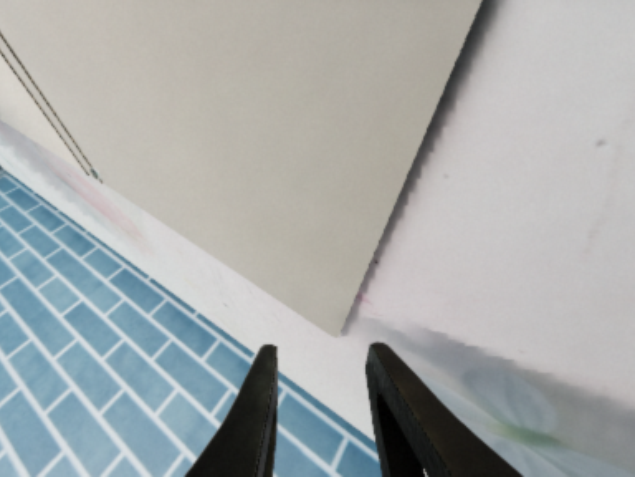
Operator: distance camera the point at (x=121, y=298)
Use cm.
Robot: about 43.6 cm
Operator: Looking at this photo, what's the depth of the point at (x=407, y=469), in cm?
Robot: about 7.3 cm
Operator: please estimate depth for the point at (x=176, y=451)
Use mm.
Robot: about 312 mm
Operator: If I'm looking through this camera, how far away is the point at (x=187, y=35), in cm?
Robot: about 7.2 cm
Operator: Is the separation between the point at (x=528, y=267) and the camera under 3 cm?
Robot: no
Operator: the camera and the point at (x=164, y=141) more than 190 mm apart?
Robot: no
